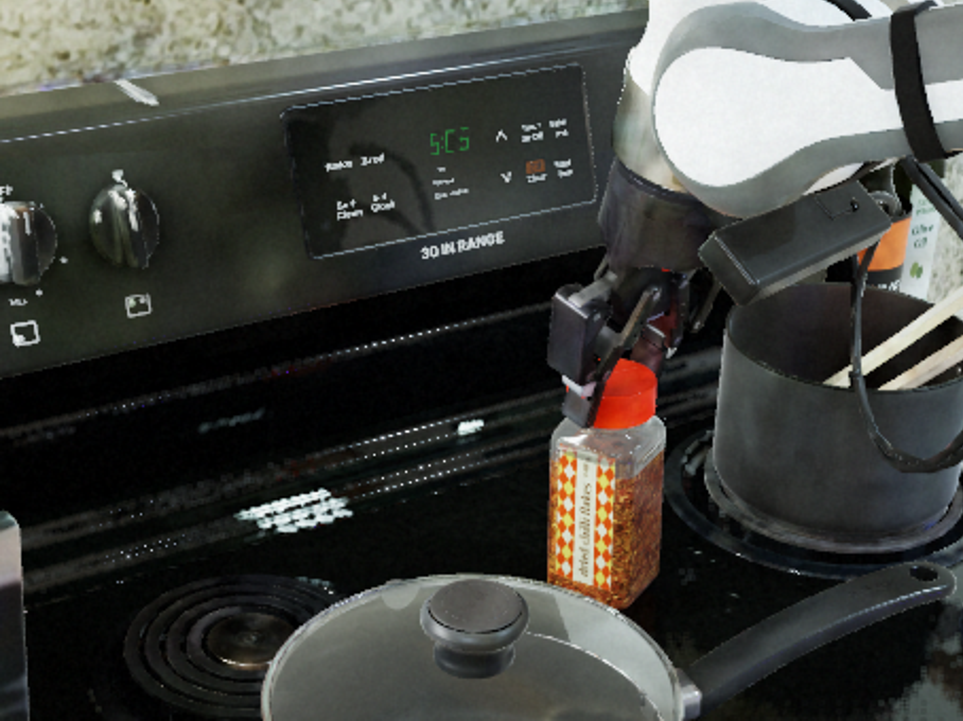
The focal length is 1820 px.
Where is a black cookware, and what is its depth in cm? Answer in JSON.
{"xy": [828, 607], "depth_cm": 97.4}
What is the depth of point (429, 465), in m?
1.293
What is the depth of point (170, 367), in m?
1.229
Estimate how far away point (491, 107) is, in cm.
125.8
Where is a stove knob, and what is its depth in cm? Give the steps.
Position in the image: (121, 234)
Opposite edges: (124, 182), (124, 266)
Size in pixels = 266 - 182 = 84 px
Real size ≈ 5.1 cm
Depth = focal length * real size / size in pixels = 1820 * 5.1 / 84 = 110.5 cm
